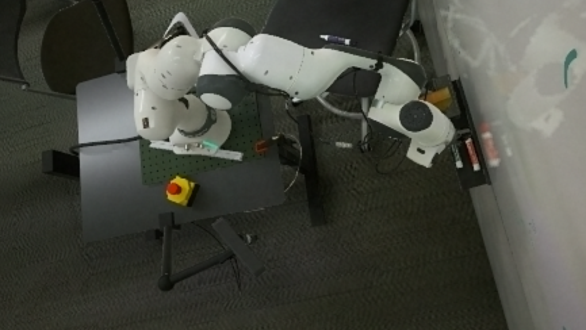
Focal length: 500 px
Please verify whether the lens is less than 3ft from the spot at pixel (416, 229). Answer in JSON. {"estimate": false}
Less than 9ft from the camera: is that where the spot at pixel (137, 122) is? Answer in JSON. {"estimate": true}
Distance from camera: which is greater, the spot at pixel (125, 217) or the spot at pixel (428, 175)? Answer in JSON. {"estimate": "spot at pixel (428, 175)"}
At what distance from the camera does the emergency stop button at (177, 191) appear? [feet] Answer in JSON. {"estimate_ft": 5.2}
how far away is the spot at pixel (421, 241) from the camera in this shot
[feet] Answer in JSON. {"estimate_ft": 7.3}
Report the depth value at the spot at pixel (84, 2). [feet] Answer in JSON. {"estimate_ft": 8.0}
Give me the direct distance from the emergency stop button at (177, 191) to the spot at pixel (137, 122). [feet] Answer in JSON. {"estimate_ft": 1.1}
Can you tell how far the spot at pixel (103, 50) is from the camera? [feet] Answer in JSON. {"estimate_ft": 7.8}
